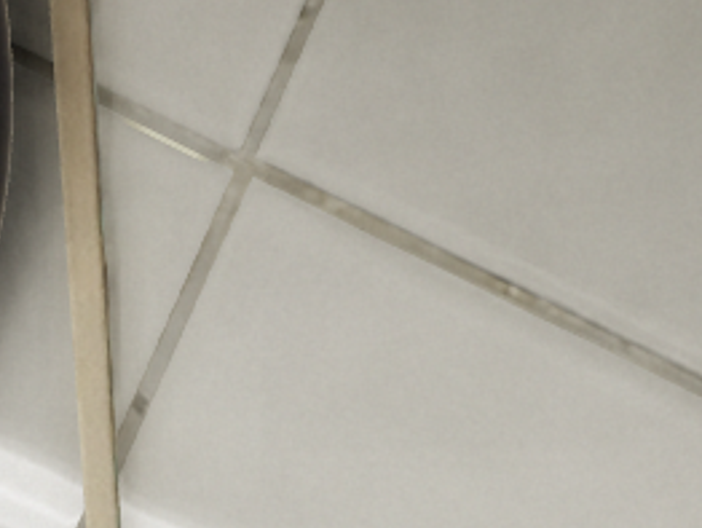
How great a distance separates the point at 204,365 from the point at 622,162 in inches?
2.71

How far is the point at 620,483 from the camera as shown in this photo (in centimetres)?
17.8

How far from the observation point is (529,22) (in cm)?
16.8

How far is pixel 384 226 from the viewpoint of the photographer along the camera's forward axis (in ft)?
0.573

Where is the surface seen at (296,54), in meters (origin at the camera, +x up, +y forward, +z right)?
(0.029, 0.172, -0.008)

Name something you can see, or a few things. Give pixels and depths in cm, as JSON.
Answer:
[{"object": "wooden chopstick", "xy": [71, 54], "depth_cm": 16.9}]

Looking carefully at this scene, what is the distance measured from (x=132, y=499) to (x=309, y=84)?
69mm

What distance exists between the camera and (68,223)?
173mm

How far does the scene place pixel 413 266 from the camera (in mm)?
175

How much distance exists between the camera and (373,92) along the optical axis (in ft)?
0.561

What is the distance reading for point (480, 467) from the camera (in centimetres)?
17.9

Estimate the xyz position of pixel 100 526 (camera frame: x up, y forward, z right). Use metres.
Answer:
(-0.041, 0.180, -0.039)

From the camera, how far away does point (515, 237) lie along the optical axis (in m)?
0.173

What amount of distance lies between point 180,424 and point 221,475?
0.033 ft
